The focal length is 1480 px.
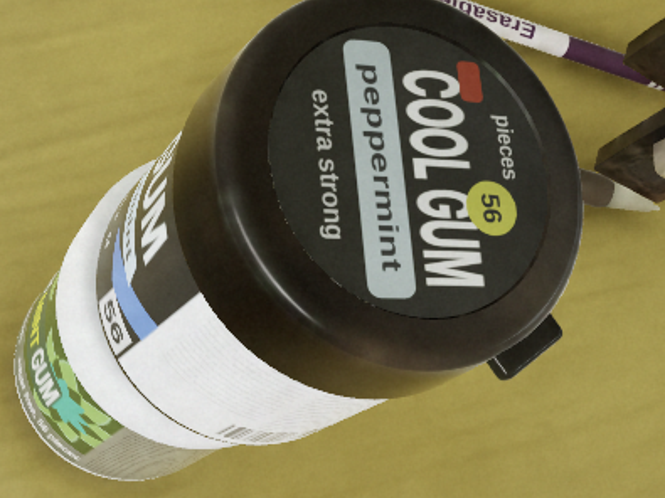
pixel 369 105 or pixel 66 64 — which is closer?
pixel 369 105

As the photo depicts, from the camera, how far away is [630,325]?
43.8cm

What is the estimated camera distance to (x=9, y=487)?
353mm

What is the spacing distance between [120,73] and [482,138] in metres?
0.18

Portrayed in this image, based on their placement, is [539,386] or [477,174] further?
[539,386]

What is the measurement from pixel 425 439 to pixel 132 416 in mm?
122

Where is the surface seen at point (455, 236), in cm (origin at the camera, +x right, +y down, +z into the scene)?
(1.9, -0.2, 22.9)

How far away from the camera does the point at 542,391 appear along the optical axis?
1.376 feet

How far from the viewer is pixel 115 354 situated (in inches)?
11.13

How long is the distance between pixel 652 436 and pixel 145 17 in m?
0.19

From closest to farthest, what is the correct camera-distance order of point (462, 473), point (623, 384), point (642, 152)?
point (642, 152), point (462, 473), point (623, 384)

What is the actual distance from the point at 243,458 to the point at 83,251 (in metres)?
0.10

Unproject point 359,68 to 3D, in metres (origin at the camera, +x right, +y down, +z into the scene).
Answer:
(0.004, -0.028, 0.231)

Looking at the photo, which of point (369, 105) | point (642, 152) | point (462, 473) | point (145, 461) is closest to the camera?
point (369, 105)

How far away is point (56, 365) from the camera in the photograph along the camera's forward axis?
322mm

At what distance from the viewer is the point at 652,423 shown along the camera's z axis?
0.43m

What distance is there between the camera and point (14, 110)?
381mm

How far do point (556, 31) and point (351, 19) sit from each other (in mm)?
230

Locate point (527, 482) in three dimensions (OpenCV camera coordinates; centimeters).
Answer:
(5.4, 6.5, 40.9)

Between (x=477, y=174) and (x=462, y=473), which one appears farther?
(x=462, y=473)

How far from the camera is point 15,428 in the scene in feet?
1.18

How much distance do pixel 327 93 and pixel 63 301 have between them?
9.9 cm

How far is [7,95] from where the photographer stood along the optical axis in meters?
0.38
